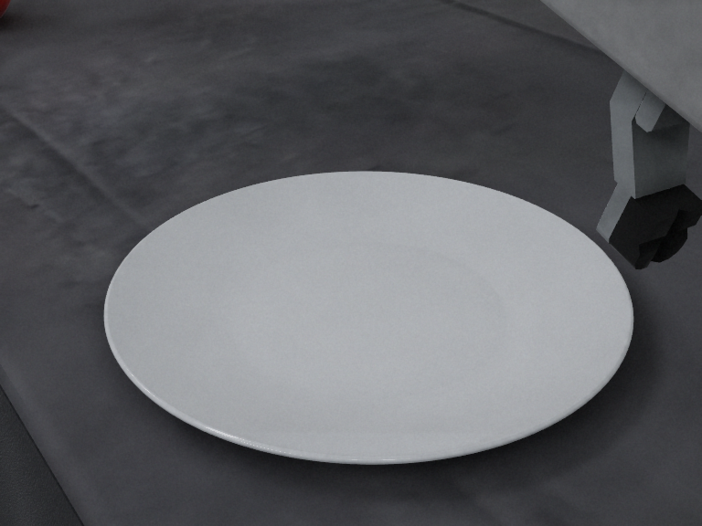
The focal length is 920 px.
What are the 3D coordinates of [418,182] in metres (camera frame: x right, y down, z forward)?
(0.028, -0.034, 0.381)

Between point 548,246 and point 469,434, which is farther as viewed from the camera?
point 548,246

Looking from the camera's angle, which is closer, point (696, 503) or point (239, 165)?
point (696, 503)

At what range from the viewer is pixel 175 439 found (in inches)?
10.56

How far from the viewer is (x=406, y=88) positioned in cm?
51.9

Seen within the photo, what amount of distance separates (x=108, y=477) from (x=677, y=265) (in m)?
0.22

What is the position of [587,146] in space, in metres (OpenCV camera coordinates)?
(0.115, -0.057, 0.449)

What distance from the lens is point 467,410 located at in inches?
10.47

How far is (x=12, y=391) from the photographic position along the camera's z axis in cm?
29.3

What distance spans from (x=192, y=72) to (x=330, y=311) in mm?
274

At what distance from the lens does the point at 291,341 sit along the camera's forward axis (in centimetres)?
30.3

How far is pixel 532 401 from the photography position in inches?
10.39

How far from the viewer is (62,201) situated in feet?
1.31

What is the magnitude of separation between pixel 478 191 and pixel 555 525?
0.16m

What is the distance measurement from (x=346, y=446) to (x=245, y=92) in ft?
1.02

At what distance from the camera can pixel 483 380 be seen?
28.3 cm

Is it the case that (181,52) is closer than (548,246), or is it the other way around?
(548,246)
